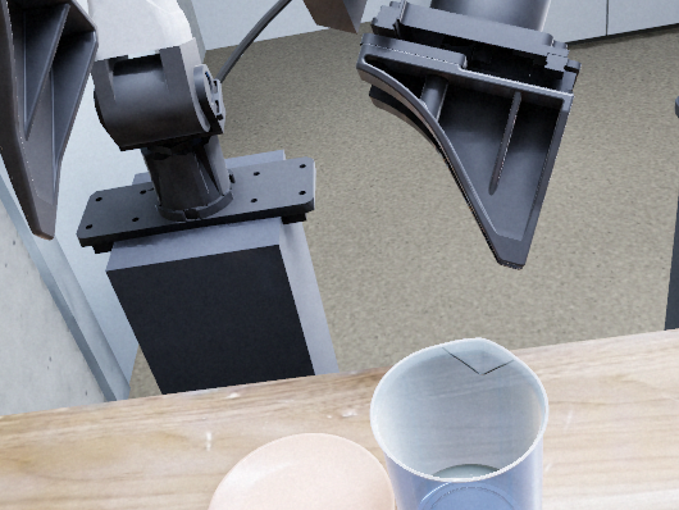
Check whether the distance from the camera to the spot at x=609, y=509 is below 22 centimeters.
Options: Yes | No
=> No
How far is the translucent blue measuring cup seen at x=455, y=506 from me, looking through this camera?
Options: 34 centimeters | 22 centimeters | 52 centimeters
=> 34 centimeters
What's the depth to the spot at x=200, y=404?
Options: 91 centimeters | 28 centimeters | 51 centimeters | 164 centimeters
=> 51 centimeters
